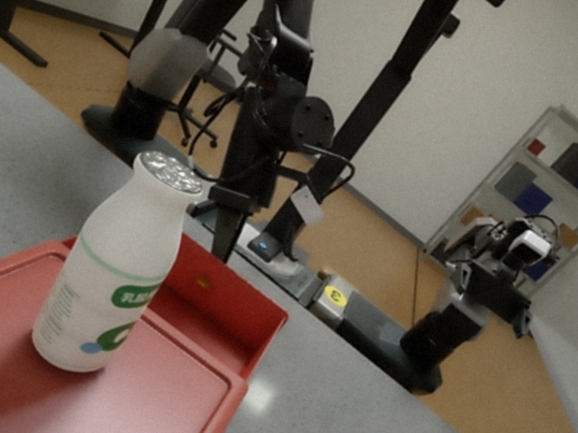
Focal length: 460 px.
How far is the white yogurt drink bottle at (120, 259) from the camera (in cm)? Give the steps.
True size ~ 13.9 cm
Edges: (63, 369), (173, 158)
Apparent size = sqrt((173 - 63)**2 + (369 - 158)**2) = 238 px
Depth = focal length * true size / apparent size = 460 * 13.9 / 238 = 26.9 cm
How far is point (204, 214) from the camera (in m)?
0.82
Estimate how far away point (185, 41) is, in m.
0.69
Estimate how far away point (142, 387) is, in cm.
30.4
